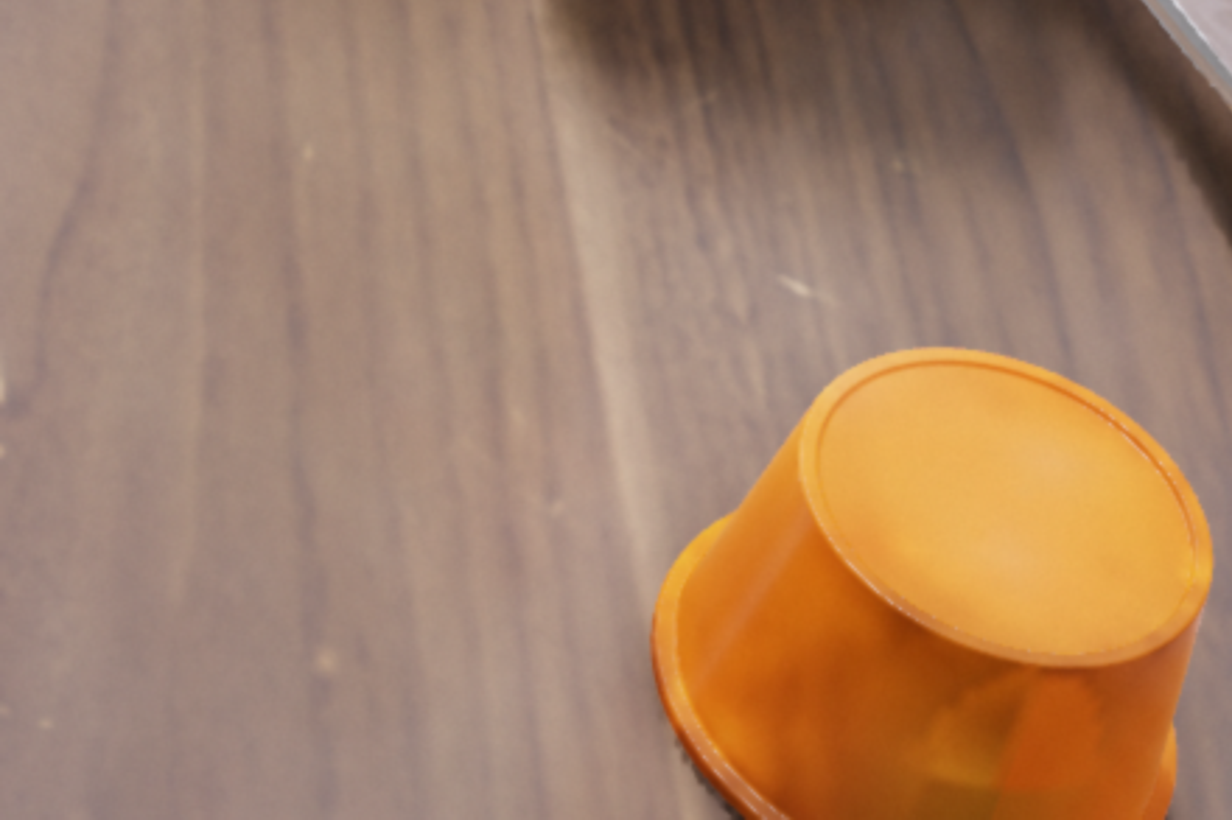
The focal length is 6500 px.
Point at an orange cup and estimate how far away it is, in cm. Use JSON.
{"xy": [922, 505], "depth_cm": 70.9}
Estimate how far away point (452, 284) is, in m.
0.760
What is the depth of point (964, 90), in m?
0.818
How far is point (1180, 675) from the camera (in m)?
0.715
